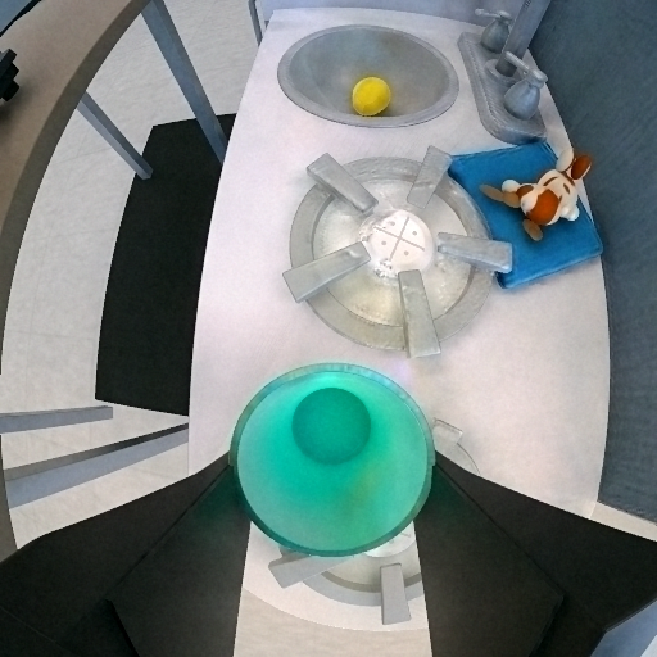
What's the camera depth reading for the green cup at pixel x=293, y=477 (centimeters)?
Answer:
10.3
How much further from the lens than the tap handle at pixel x=524, y=95 is the toy sink bowl at pixel x=407, y=58 (centimeters)?
Answer:
7.5
Please report the distance between the lens and pixel x=222, y=350. In centimeters, please.
Answer:
19.7
How much is the distance from the green cup at pixel x=293, y=477 to the toy sink bowl at pixel x=407, y=58 (centimeters)?
Answer:
37.0
Tell me how far into the scene pixel x=397, y=98 sits, measured from the camera. In centimeters, please.
Answer:
28.2
